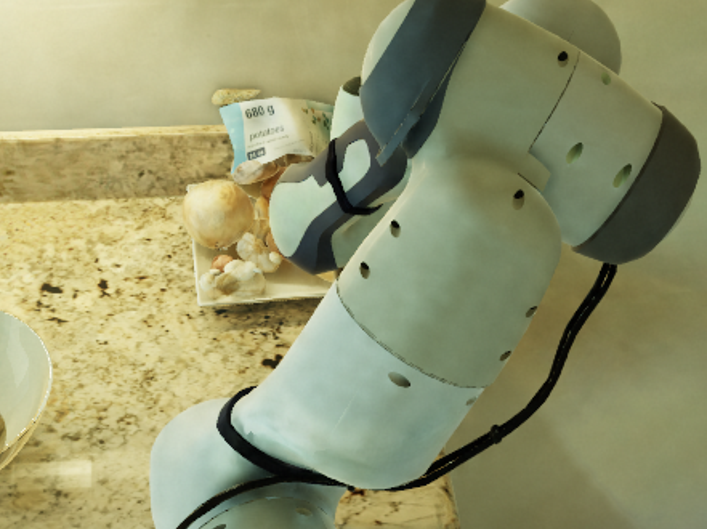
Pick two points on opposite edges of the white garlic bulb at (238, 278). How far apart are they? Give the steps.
Physical span ≈ 8.5 cm
Opposite edges: (198, 282), (264, 276)
Span in pixels = √((264 - 198)² + (282 - 276)²) = 66 px
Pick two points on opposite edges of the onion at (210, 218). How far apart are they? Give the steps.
Physical span ≈ 9.0 cm
Opposite edges: (192, 237), (241, 188)
Span in pixels = √((241 - 192)² + (237 - 188)²) = 69 px
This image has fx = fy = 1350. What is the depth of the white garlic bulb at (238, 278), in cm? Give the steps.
Distance from the camera = focal length · physical span / span in pixels = 1350 · 8.5 / 66 = 173.9 cm
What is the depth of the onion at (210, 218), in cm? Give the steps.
Distance from the camera = focal length · physical span / span in pixels = 1350 · 9.0 / 69 = 176.1 cm
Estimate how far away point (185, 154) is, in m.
1.86
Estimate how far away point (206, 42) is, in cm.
179.2
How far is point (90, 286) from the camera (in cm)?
172.9
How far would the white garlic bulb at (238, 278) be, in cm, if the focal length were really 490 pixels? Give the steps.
Distance from the camera = focal length · physical span / span in pixels = 490 · 8.5 / 66 = 63.1 cm
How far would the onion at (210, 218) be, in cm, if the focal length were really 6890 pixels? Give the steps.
Distance from the camera = focal length · physical span / span in pixels = 6890 · 9.0 / 69 = 898.7 cm
